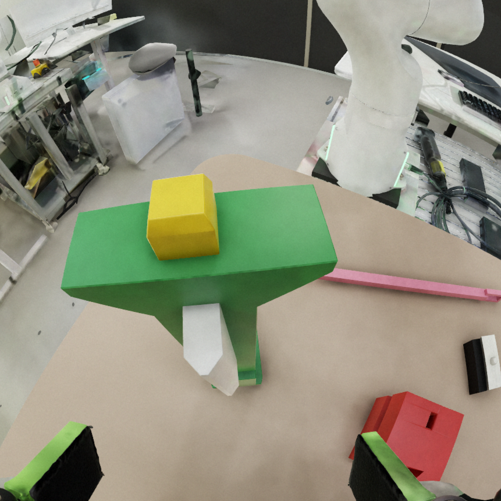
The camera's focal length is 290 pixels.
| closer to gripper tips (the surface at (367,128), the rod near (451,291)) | The rod near (451,291). |
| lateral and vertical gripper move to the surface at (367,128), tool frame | Right: 20.7 cm, up: 28.9 cm. |
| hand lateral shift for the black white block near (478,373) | Right: 22.7 cm. |
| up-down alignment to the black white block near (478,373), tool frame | Down: 2.9 cm. |
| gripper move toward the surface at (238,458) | Right: 0.7 cm, down: 7.9 cm, forward: 11.0 cm. |
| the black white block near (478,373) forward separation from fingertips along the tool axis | 10.1 cm. |
